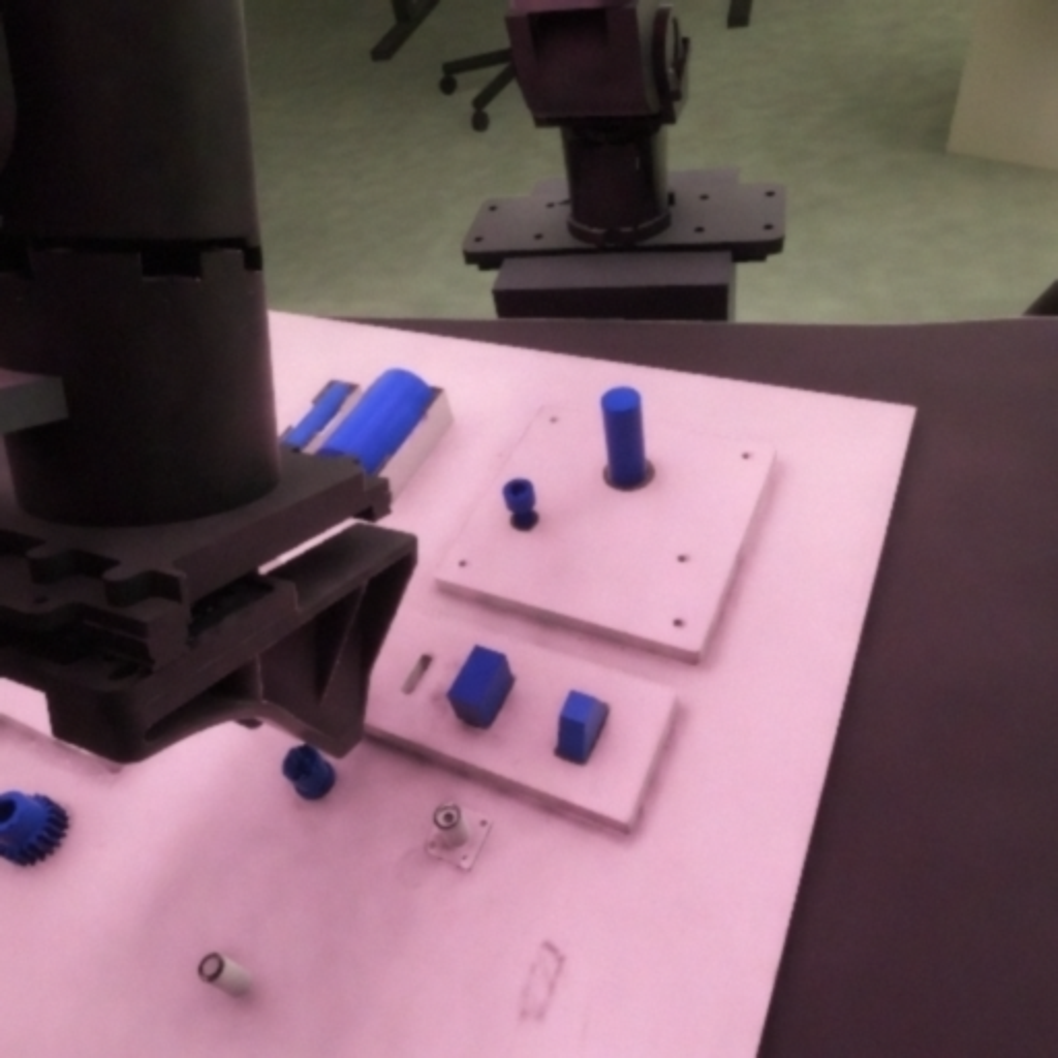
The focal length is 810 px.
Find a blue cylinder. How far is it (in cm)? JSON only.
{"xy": [623, 449], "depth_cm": 32.7}
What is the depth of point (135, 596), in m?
0.15
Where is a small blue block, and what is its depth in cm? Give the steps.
Location: (488, 685)
Edges: (462, 718), (498, 653)
Size in pixels = sqrt((498 - 462)^2 + (718 - 653)^2) = 74 px
True size ≈ 2.6 cm
Depth = focal length * true size / size in pixels = 810 * 2.6 / 74 = 28.5 cm
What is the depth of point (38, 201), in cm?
14.3
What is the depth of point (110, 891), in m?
0.27
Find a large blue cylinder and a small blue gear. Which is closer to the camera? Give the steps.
Large blue cylinder: at (395, 399), depth ≈ 37.3 cm
Small blue gear: at (21, 823), depth ≈ 27.1 cm
Compare the depths: 27.1 < 37.3
Closer: small blue gear
